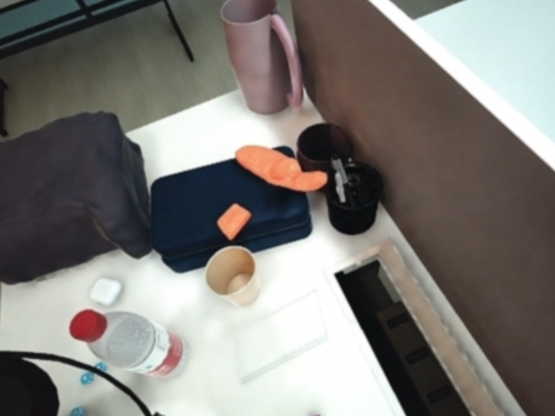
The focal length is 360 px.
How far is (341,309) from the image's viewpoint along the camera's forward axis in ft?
1.830

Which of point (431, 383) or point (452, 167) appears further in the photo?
point (431, 383)

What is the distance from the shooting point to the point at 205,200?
23.64 inches

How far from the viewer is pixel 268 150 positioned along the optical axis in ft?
1.926

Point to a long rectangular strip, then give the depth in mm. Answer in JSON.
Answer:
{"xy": [479, 393], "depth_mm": 442}

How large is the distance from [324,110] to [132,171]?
1.258ft

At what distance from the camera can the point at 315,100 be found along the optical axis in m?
0.737

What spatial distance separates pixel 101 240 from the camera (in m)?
0.612

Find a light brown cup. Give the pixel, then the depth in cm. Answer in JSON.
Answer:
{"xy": [225, 269], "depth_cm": 57.6}

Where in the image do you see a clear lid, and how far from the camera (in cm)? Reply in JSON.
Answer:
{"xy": [287, 335], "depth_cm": 52.5}

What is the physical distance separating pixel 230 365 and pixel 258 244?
0.189m

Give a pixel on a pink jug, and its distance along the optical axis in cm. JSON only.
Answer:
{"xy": [272, 52], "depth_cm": 67.0}

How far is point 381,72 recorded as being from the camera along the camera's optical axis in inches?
16.51

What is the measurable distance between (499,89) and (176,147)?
2.282ft

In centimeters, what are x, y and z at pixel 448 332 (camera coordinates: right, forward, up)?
(22.4, 46.5, -16.3)

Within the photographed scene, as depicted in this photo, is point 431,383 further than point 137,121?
No

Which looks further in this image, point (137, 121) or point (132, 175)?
point (137, 121)

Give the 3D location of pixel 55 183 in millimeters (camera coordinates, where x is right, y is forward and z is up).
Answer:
(-361, 596, 40)

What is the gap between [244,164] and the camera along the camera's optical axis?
1.928 ft

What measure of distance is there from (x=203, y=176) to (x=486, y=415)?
20.89 inches

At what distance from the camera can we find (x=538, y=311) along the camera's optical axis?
0.326 metres
